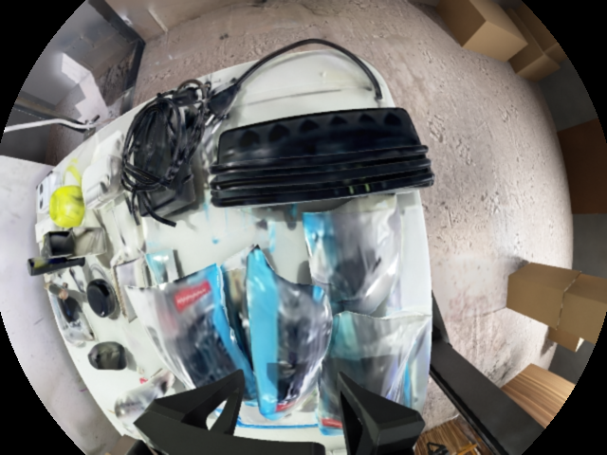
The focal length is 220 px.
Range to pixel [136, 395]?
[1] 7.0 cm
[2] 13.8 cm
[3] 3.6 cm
[2] 13.8 cm
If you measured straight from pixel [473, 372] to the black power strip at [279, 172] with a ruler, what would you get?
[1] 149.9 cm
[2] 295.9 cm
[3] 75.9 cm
[3] 75.9 cm
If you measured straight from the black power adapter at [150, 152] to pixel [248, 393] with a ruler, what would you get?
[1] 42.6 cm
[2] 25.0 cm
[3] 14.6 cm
[2] 25.0 cm
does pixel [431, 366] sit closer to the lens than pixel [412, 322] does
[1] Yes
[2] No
[2] No
